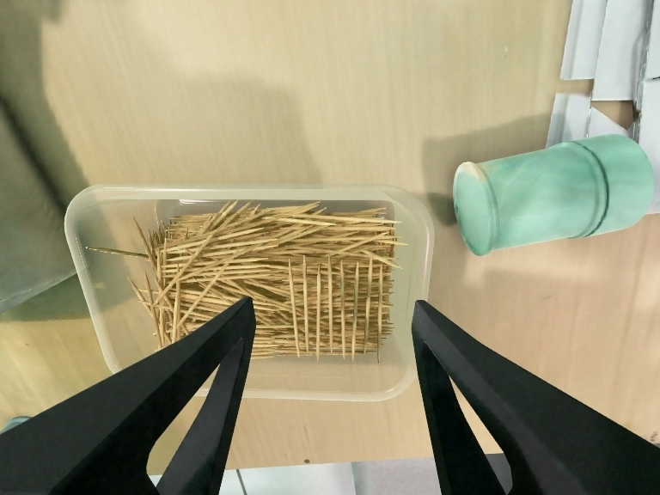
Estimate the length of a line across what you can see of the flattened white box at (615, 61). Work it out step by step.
Actual size ≈ 2.1 cm
Edge pixels: (597, 59), (640, 64)
Size in pixels = √((640 - 597)² + (64 - 59)²) = 43 px
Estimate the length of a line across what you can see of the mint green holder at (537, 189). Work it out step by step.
Actual size ≈ 4.3 cm
Edge pixels: (545, 148), (563, 238)
Size in pixels = √((563 - 545)² + (238 - 148)²) = 92 px
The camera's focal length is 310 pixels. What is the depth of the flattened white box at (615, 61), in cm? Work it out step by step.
Depth = focal length · actual size / size in pixels = 310 · 2.1 / 43 = 15.1 cm
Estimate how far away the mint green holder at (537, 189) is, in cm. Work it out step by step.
Depth = focal length · actual size / size in pixels = 310 · 4.3 / 92 = 14.5 cm
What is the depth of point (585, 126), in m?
0.166
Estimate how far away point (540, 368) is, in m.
0.224
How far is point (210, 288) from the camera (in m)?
0.172
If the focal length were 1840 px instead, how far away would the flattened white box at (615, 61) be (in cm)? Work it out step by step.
Depth = focal length · actual size / size in pixels = 1840 · 2.1 / 43 = 89.9 cm
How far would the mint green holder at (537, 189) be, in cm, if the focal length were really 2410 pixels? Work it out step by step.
Depth = focal length · actual size / size in pixels = 2410 · 4.3 / 92 = 112.6 cm
